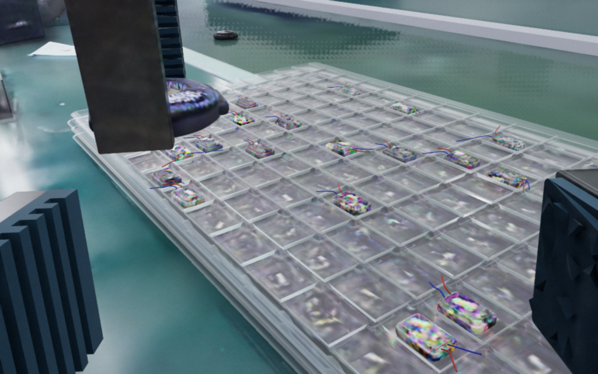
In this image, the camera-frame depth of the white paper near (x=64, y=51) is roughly 88.0cm.
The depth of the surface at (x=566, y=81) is 67.1cm.
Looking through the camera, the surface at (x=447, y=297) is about 23.6cm away.
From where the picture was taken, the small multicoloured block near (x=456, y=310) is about 22.8cm away.
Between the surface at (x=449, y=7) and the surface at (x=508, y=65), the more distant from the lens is the surface at (x=449, y=7).
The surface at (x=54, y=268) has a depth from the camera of 6.7cm.
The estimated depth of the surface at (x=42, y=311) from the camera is 6.4cm.
